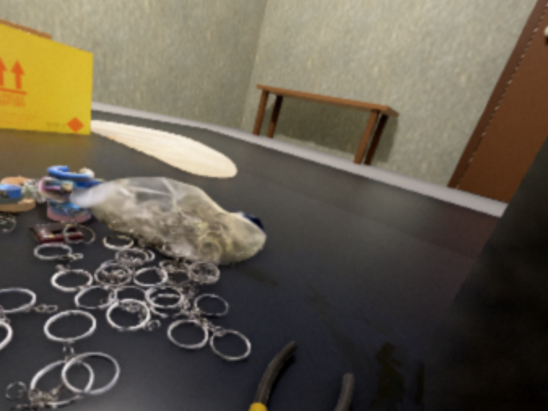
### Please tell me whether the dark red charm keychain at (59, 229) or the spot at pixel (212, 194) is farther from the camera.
The spot at pixel (212, 194).

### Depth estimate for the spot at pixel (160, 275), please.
Around 9.7in.

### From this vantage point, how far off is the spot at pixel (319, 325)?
Around 9.8in.

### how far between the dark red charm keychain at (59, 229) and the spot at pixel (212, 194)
Around 12.1in.

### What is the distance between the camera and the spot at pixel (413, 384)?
Around 8.4in.

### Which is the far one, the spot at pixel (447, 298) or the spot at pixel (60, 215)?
The spot at pixel (447, 298).

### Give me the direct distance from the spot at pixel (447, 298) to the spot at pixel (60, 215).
Around 17.8in.

